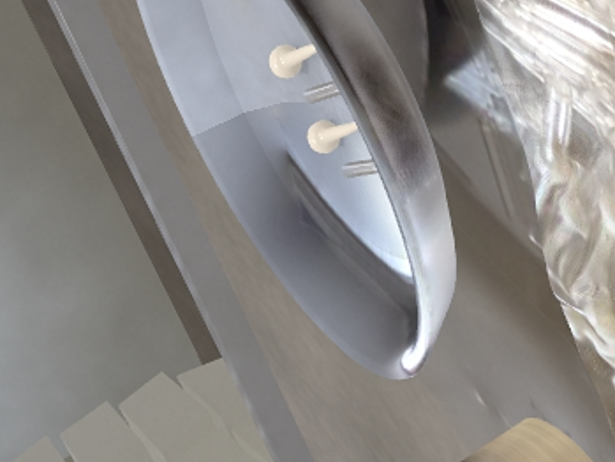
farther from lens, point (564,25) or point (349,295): Point (349,295).
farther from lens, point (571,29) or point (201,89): Point (201,89).
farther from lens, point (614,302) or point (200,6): Point (200,6).
